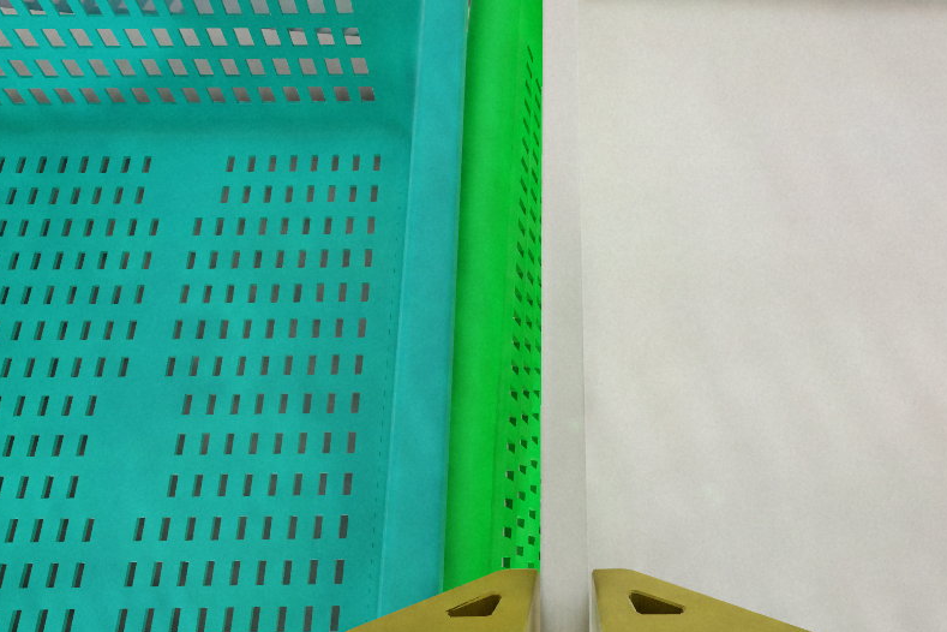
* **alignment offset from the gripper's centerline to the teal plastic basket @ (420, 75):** left by 4.1 centimetres, then up by 5.0 centimetres
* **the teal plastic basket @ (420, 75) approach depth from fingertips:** 14.4 centimetres
